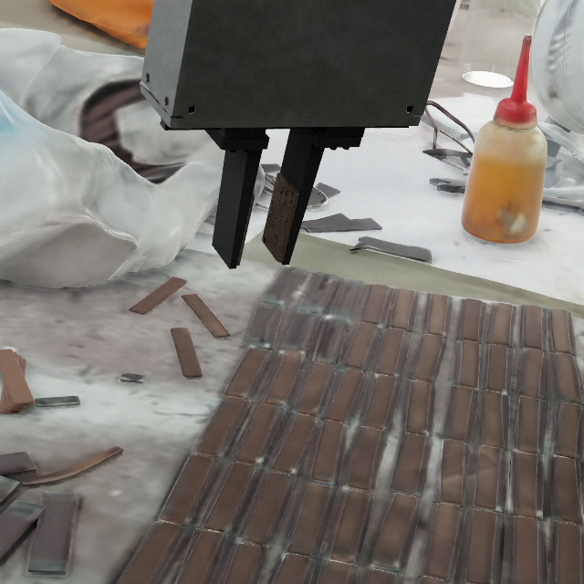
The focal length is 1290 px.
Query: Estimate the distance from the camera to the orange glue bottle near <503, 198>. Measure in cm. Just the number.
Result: 105.6
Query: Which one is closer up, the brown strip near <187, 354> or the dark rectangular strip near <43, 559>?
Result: dark rectangular strip
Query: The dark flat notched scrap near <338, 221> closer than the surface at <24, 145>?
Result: nope
